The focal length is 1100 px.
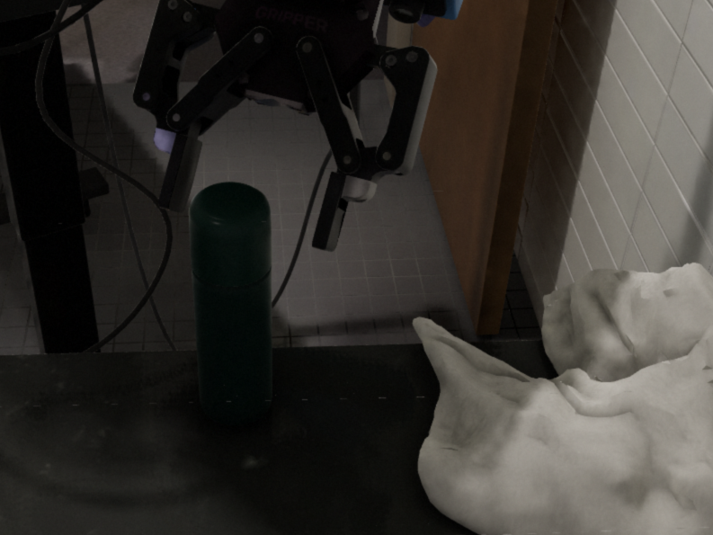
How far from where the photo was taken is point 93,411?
581mm

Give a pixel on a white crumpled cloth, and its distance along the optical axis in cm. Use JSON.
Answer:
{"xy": [697, 450], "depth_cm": 51.7}

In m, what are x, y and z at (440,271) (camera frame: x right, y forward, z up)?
(0.161, 2.103, -0.009)

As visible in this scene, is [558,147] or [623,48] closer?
[623,48]

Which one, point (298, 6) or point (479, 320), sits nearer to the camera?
point (298, 6)

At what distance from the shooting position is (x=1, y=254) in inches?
82.15

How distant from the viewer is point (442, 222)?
7.206ft

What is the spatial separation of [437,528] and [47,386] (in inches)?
8.82

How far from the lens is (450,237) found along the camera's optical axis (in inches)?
84.06

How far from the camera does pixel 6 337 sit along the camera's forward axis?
1.914 m

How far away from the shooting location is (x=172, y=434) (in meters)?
0.571

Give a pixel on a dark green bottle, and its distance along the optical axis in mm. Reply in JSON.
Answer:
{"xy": [244, 359], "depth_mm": 545}

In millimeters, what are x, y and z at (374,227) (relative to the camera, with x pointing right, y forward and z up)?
(36, 2202, 81)

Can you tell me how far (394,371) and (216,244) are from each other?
0.159 meters

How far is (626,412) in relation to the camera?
0.534m

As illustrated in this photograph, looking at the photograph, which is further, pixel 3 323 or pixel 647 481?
pixel 3 323

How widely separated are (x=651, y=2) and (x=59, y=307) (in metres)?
0.845

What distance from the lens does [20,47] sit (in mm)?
595

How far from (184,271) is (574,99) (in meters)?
0.795
